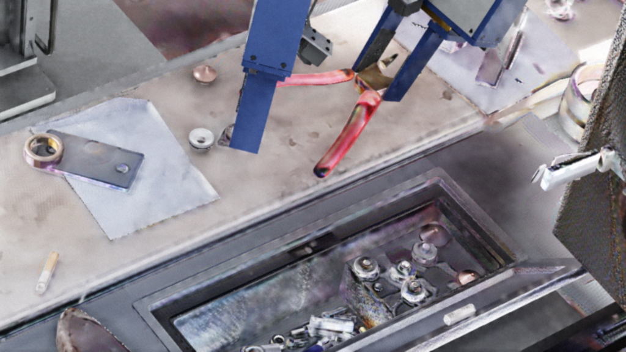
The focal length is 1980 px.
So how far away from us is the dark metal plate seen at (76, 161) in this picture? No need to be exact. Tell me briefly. Roughly 6ft from the viewpoint.
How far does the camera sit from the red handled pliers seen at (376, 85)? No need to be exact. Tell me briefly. About 6ft.
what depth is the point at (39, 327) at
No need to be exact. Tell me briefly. 6ft.
